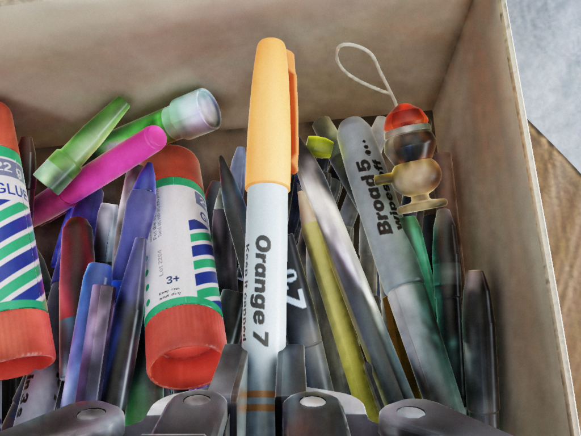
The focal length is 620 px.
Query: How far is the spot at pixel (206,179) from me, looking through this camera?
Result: ~27.6 cm
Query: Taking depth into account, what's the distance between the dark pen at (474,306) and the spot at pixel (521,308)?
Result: ~1.9 cm
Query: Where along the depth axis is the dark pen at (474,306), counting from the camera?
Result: ~19.2 cm
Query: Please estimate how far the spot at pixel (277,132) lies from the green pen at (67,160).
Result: ~9.7 cm
